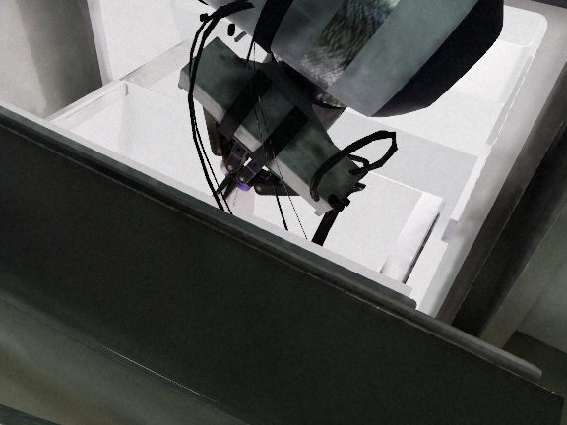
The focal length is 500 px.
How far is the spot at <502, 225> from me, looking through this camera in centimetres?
Around 68.9 centimeters

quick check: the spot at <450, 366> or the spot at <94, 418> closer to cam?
The spot at <450, 366>

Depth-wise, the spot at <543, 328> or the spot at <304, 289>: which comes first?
The spot at <304, 289>

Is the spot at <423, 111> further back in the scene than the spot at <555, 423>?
Yes

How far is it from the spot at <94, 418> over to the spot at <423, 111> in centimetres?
Around 126.2 centimeters

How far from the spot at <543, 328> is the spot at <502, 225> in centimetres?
Around 37.3 centimeters

